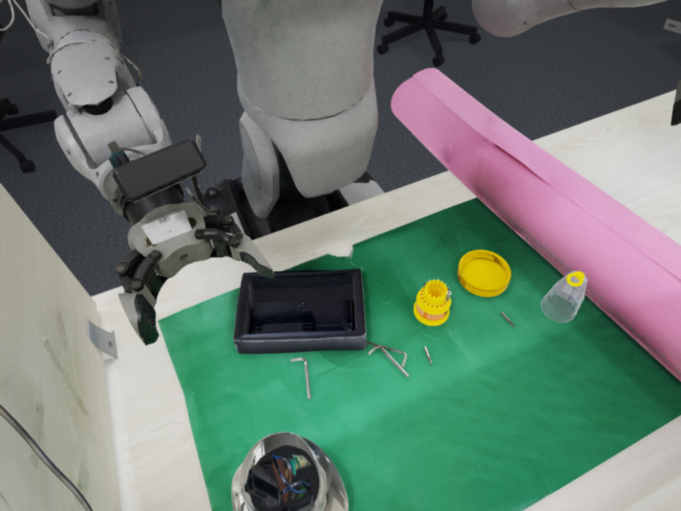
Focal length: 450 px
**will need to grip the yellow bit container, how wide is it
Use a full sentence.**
The yellow bit container is roughly 4.8 cm across.

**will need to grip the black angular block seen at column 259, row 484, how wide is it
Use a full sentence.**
The width across the black angular block seen at column 259, row 484 works out to 3.6 cm.

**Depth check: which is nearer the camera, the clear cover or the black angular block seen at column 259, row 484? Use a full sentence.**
Measured from the camera, the closer of the clear cover and the black angular block seen at column 259, row 484 is the black angular block.

